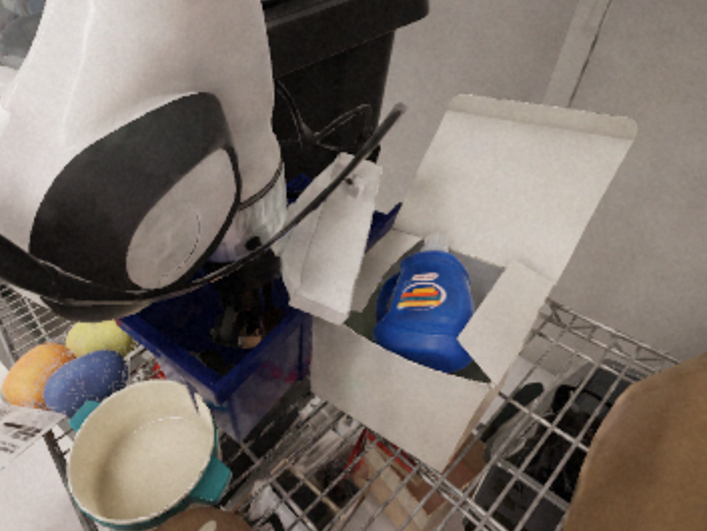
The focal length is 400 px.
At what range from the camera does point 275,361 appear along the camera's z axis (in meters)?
0.35

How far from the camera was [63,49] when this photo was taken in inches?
4.78

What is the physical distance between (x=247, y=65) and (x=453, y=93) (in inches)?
40.76

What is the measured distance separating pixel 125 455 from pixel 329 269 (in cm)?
28.3

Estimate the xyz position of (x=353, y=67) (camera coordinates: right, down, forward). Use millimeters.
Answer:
(-15, -239, 515)

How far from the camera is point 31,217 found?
0.11 m

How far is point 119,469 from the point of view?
0.33 meters

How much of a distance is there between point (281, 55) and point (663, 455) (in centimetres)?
43.7

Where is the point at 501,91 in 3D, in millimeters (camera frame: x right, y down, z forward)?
(301, -394, 1058)

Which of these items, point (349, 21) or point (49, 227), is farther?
point (349, 21)

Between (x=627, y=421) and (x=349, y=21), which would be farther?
(x=349, y=21)

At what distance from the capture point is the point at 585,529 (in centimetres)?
33.5

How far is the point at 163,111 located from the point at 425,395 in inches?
10.40

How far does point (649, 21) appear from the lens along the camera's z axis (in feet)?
2.86

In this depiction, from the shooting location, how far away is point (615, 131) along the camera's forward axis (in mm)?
368

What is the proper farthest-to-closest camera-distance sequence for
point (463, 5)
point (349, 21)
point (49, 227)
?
point (463, 5), point (349, 21), point (49, 227)

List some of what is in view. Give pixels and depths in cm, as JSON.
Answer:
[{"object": "white pot", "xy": [117, 457], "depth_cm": 33.9}, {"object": "white open box", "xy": [489, 207], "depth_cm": 39.3}]

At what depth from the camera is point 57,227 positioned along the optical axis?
0.11 metres
